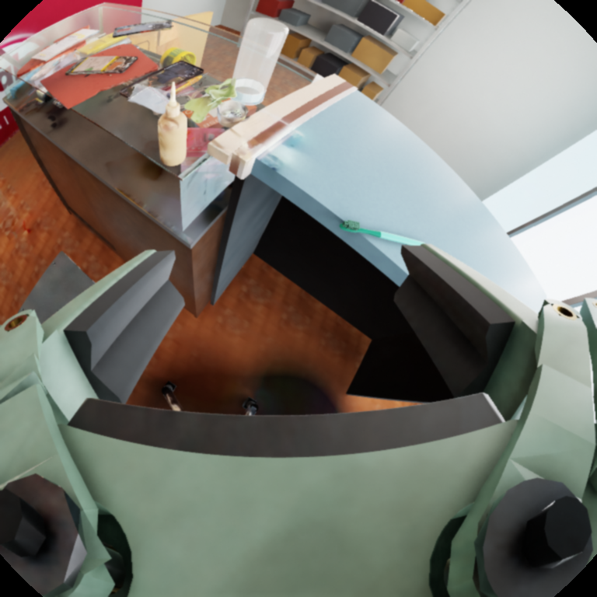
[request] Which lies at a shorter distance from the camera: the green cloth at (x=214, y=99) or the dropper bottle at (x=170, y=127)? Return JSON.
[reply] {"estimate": "dropper bottle"}
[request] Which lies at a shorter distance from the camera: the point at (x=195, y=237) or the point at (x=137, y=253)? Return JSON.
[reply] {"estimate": "point at (x=195, y=237)"}
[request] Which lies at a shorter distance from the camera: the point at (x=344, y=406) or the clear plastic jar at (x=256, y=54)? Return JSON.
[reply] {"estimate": "clear plastic jar at (x=256, y=54)"}
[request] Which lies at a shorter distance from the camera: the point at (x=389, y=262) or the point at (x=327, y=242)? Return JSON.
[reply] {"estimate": "point at (x=389, y=262)"}
